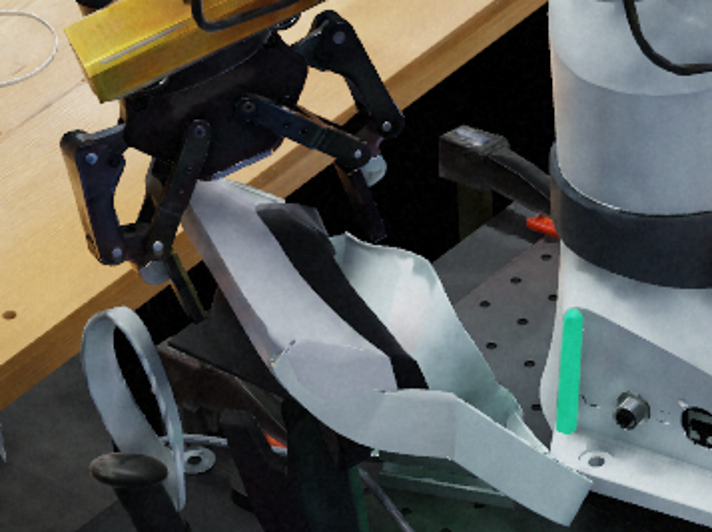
Query: Estimate, in the real 3D scene, the distance from the dark upright handle at 162,489 to the white curved headgear at 431,391. Report lengths in metres. Use a full sentence.
Result: A string stretched from the dark upright handle at 162,489 to the white curved headgear at 431,391 would measure 0.15 m.
Query: How far is it from the spot at 601,307 over to the spot at 98,451 in metres? Use a full sentence.
Result: The spot at 98,451 lies at a distance from the spot at 601,307 of about 1.56 m.
Query: Compute the depth of the spot at 354,76 in camera coordinates. Report lengths in metres. Use a full sentence.
Result: The distance between the camera and the spot at 354,76 comes out to 1.94 m.
Query: So how far away from us is the spot at 98,451 in this picture in metres? Use a full sentence.
Result: Relative to the camera, the spot at 98,451 sits at a depth of 3.56 m.
